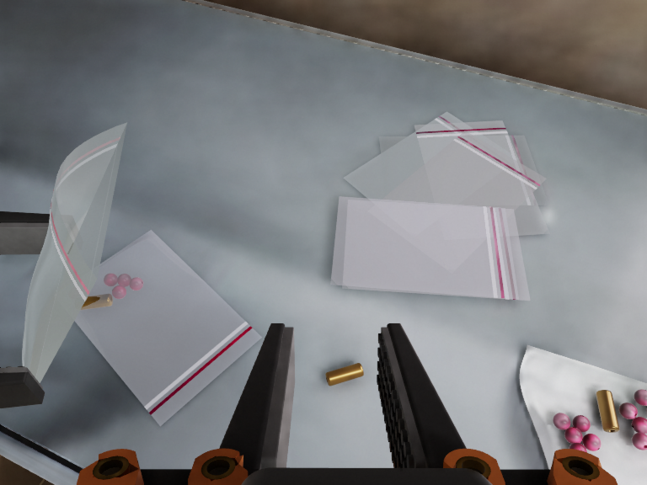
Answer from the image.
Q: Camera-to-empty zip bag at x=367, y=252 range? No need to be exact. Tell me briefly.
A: Around 12 inches.
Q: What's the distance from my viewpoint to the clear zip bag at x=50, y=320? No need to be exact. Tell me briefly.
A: Looks like 7 inches.
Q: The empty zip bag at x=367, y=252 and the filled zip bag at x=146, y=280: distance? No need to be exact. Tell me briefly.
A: Close to 5 inches.
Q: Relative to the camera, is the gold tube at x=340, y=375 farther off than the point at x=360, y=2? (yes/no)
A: no
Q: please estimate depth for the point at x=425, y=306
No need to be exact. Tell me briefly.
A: Looks like 12 inches.
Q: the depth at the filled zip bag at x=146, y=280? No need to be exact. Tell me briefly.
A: That's 12 inches.
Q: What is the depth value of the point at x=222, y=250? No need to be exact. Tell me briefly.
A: I'd estimate 12 inches.
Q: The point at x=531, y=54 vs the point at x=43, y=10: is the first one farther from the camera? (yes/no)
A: yes
